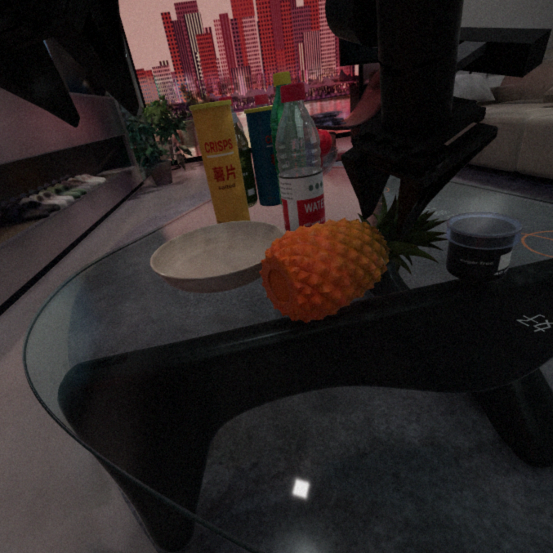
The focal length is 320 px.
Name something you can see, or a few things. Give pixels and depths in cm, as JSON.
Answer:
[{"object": "pineapple", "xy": [310, 258], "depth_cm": 27.8}, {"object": "yellow lidded chip can", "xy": [225, 160], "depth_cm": 54.0}, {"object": "beige dish", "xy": [217, 256], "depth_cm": 49.8}, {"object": "small black cup", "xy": [481, 262], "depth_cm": 34.0}, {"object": "red capped water bottle", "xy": [296, 142], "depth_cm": 40.9}]

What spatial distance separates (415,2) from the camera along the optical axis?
0.20 metres

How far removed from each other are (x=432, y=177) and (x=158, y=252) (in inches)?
14.20

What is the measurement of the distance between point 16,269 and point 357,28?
1.63 metres

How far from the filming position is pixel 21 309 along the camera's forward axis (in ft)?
4.11

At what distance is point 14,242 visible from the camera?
1.37 m

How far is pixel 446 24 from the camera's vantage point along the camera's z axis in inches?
8.42

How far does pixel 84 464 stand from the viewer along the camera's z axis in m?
0.64

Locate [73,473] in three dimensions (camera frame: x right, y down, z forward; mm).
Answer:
(-401, 386, 628)

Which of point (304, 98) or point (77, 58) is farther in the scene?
point (304, 98)

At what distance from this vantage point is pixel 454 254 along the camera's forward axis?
35.8 centimetres

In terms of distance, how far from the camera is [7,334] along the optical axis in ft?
3.63

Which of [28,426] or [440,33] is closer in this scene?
[440,33]

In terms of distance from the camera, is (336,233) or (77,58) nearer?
(77,58)

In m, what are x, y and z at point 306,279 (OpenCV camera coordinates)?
(0.026, 0.002, 0.277)

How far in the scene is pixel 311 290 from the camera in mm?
278

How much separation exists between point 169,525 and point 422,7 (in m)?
0.63

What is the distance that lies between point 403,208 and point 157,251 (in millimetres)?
333
